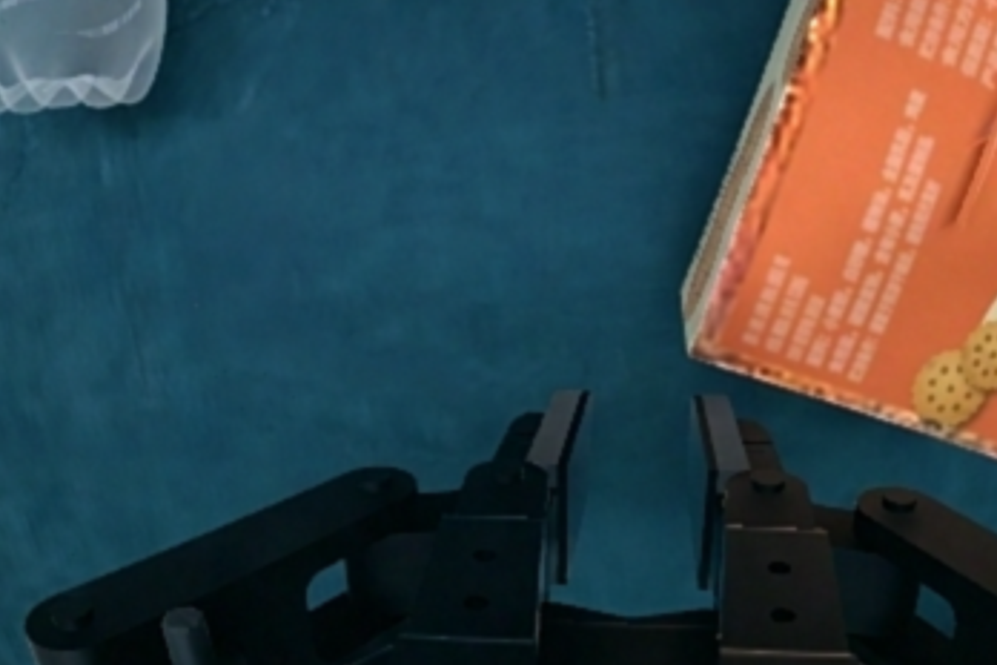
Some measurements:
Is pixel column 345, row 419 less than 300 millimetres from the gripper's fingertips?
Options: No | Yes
Yes

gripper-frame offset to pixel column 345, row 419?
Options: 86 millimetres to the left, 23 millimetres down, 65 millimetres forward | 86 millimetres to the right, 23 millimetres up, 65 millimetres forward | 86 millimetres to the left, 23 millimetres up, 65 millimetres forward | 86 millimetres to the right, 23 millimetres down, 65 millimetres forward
86 millimetres to the left, 23 millimetres down, 65 millimetres forward

